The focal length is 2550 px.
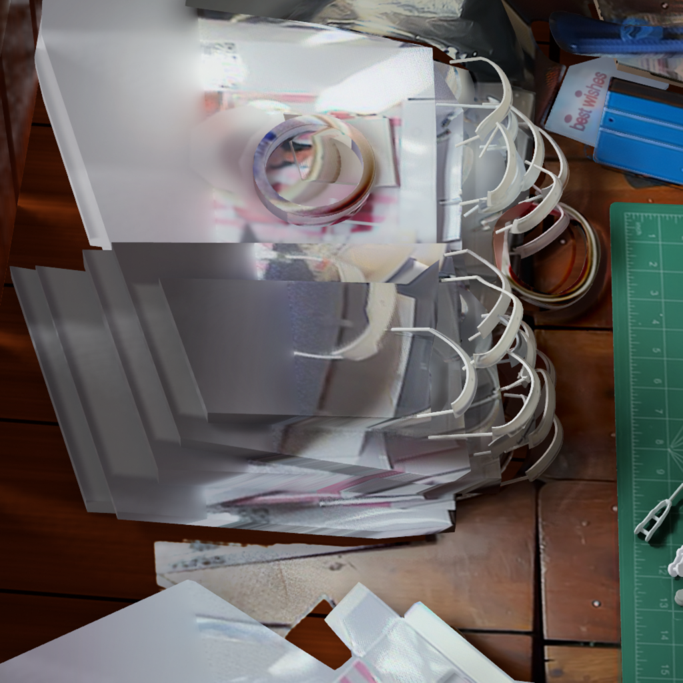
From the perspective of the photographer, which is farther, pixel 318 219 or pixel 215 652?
pixel 318 219

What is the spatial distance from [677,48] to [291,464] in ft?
1.612

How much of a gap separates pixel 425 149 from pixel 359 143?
0.179 ft

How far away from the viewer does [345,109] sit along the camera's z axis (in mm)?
1908

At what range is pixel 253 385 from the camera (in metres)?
1.738

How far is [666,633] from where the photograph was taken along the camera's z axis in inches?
68.11

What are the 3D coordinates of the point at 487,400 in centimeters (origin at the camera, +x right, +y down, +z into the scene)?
(10.1, 4.1, 176.9)

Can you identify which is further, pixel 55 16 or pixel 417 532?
pixel 55 16

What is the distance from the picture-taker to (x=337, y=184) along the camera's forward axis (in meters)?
1.871

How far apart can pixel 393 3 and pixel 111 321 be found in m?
0.337

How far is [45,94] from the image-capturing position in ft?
6.291

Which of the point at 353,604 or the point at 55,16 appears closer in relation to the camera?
the point at 353,604

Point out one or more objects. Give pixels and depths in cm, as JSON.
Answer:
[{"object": "tape roll", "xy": [306, 218], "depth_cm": 183.9}, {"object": "blue cutter knife", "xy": [589, 33], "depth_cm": 198.2}]

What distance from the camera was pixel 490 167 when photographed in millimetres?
1908

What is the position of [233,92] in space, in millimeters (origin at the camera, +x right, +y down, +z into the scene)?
(-81, -187, 1913)

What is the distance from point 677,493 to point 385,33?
42.1 centimetres

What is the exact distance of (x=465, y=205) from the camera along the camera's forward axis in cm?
188.9

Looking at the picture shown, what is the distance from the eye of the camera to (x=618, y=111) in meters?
1.958
